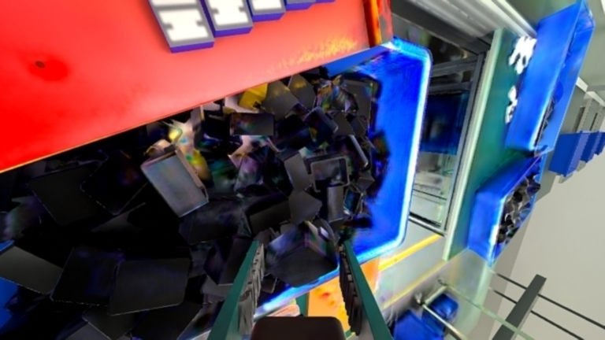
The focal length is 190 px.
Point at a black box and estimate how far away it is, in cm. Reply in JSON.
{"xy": [312, 250], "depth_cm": 11.6}
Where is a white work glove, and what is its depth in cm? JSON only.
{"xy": [524, 48], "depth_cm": 66.4}
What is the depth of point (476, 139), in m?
0.689
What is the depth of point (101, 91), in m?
0.084
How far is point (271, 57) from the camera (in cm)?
11.7
